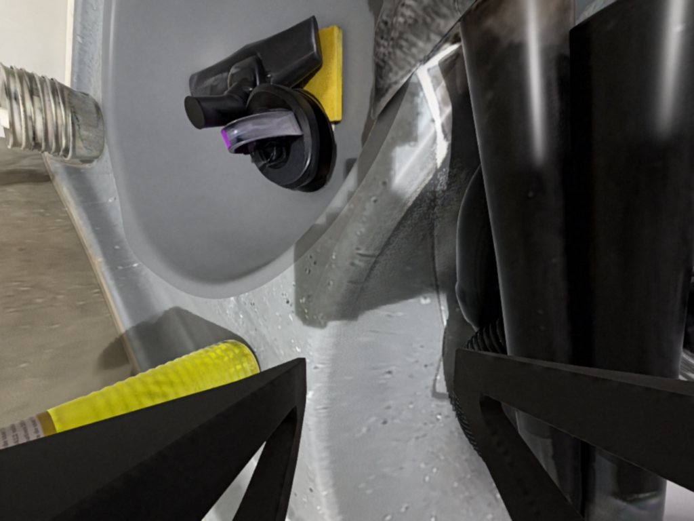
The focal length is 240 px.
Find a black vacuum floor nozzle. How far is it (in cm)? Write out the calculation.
Location: (280, 55)
Opposite edges: (186, 113), (319, 39)
Size in pixels = sqrt((319 - 186)^2 + (113 - 39)^2) = 152 px
True size ≈ 20.8 cm
Depth = focal length * true size / size in pixels = 240 * 20.8 / 152 = 32.8 cm
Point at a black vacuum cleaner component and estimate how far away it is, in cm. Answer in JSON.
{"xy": [273, 128], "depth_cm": 30.0}
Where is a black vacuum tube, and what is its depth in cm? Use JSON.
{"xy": [515, 131], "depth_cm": 9.1}
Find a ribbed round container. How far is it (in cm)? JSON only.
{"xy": [41, 83], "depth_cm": 32.4}
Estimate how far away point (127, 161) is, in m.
0.38
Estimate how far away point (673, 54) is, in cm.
6.5
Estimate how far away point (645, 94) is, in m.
0.07
